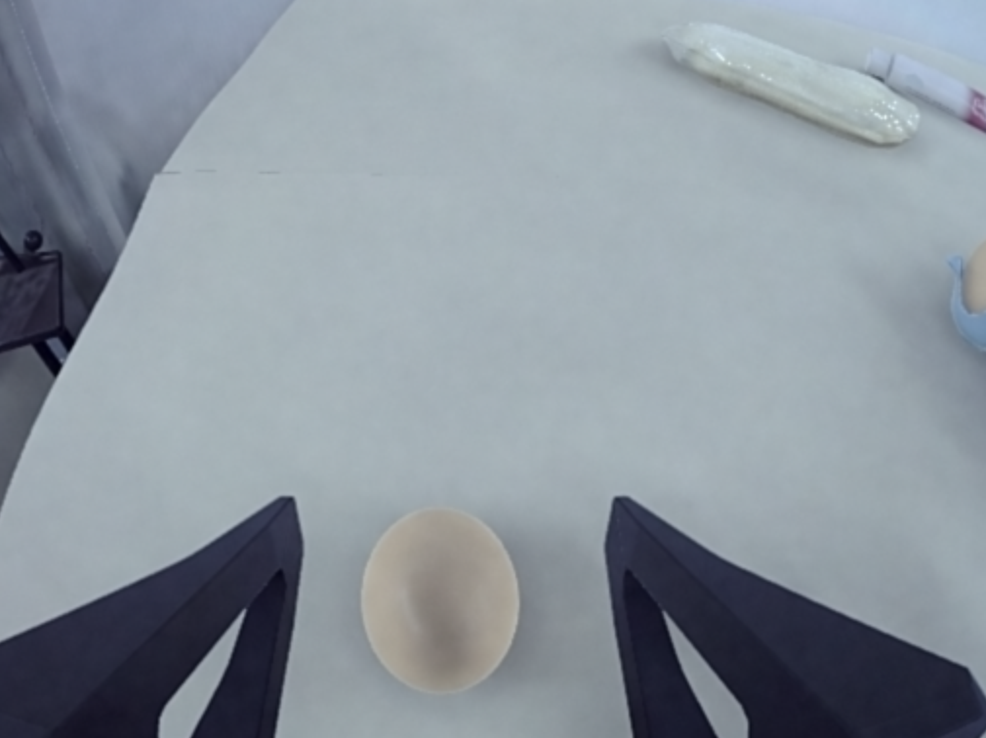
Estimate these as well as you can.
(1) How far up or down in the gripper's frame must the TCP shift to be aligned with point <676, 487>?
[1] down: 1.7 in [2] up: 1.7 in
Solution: 1
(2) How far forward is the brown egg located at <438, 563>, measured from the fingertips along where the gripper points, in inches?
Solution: 0.5 in
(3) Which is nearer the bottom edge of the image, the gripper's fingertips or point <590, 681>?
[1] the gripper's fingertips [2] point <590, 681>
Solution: 2
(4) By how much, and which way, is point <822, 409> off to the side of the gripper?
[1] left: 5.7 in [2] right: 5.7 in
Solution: 2
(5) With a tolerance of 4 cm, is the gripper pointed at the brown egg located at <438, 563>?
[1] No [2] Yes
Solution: 2
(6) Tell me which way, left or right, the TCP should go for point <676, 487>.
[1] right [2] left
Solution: 1
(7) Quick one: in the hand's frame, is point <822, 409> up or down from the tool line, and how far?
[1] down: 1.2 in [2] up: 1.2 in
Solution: 1
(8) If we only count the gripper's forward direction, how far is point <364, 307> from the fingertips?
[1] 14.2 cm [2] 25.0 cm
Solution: 1
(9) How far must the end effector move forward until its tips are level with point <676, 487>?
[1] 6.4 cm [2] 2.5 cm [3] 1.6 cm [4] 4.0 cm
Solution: 1
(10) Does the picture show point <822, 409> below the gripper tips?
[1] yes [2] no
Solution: 2
